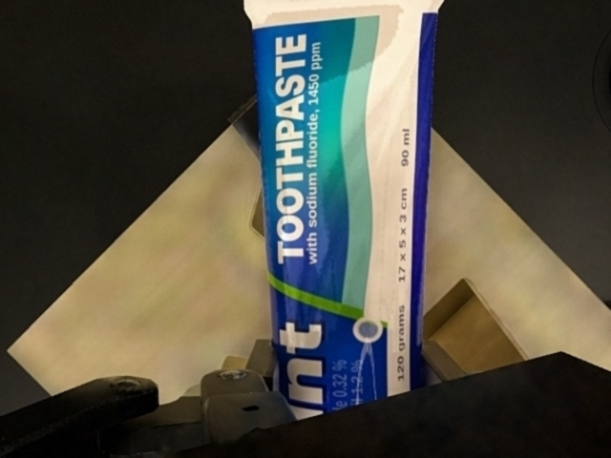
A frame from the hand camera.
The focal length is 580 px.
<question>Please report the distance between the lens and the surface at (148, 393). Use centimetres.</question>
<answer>10.0 centimetres</answer>
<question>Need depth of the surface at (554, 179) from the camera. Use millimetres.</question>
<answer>316 millimetres</answer>
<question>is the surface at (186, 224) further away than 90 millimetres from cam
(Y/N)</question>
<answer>Y</answer>
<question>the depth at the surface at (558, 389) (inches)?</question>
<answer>0.9 inches</answer>
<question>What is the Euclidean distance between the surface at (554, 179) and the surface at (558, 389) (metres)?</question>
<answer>0.322 metres</answer>
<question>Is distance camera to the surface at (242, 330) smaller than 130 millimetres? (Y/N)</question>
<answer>N</answer>
